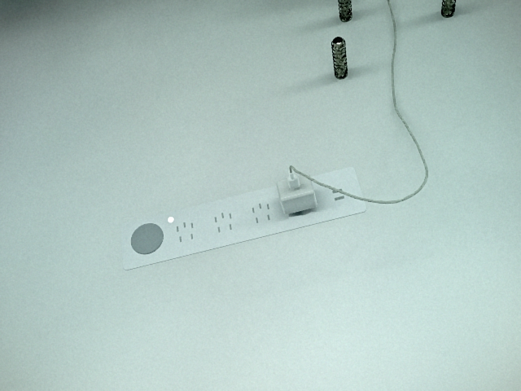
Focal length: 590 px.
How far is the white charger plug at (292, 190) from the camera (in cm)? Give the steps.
True size ≈ 3.5 cm
Endpoints: (278, 194), (312, 186)
Size in the image = sqrt((312 - 278)^2 + (194 - 186)^2) = 35 px
Distance from the camera = focal length * true size / size in the image = 590 * 3.5 / 35 = 59.0 cm
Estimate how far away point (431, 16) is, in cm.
72.2
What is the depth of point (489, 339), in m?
0.529
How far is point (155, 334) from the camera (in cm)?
58.8
